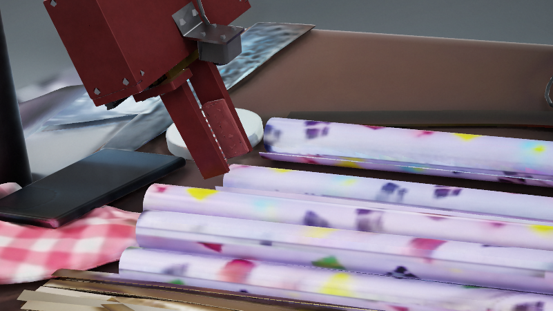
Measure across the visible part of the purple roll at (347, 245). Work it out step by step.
Actual span ~ 2.7 cm
Edges: (344, 270), (349, 230)
Span in the image = sqrt((349 - 344)**2 + (270 - 230)**2) = 40 px
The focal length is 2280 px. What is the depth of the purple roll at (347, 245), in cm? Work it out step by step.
Distance from the camera = focal length * actual span / span in the image = 2280 * 2.7 / 40 = 153.9 cm
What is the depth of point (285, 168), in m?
1.78
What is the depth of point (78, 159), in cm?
185.8
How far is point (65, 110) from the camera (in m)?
1.94
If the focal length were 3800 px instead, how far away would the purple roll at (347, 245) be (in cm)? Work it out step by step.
Distance from the camera = focal length * actual span / span in the image = 3800 * 2.7 / 40 = 256.5 cm
